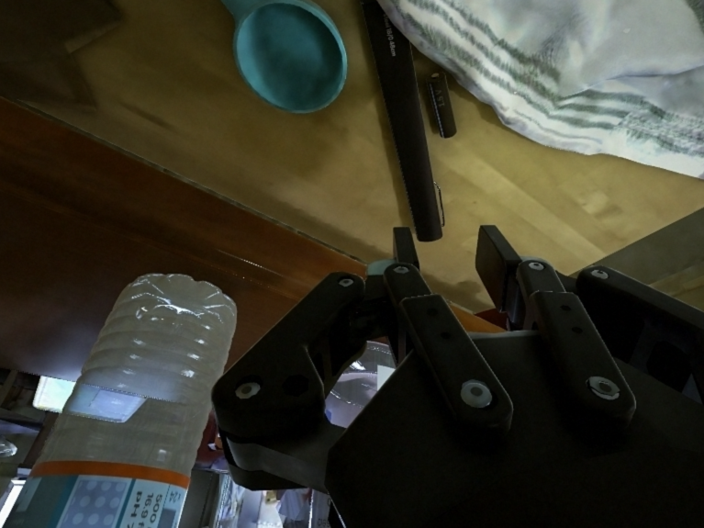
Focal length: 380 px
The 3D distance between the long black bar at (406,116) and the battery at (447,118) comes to 0.033 metres.
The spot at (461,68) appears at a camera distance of 0.251 metres.
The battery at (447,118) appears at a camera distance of 0.293 metres.
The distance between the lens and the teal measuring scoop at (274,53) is 0.277 metres.
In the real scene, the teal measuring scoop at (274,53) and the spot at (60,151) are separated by 0.152 metres, point to point.
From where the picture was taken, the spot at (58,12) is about 0.270 metres away.
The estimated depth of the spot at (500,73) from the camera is 0.263 metres.
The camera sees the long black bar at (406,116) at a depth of 0.291 metres.
